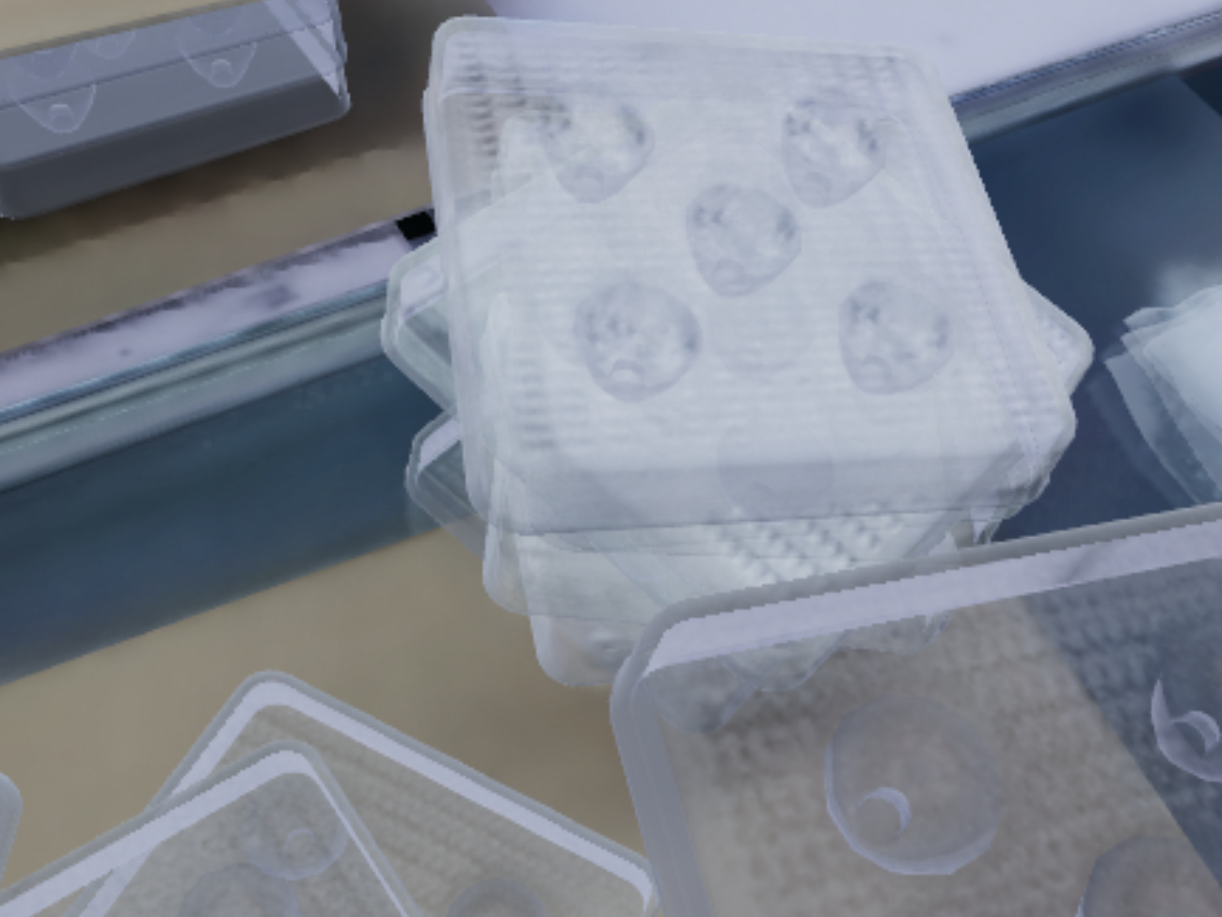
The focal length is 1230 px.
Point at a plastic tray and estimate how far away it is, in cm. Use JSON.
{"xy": [602, 193], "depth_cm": 21.0}
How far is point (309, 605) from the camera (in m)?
0.290
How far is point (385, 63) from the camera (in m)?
0.376
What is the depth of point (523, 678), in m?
0.293
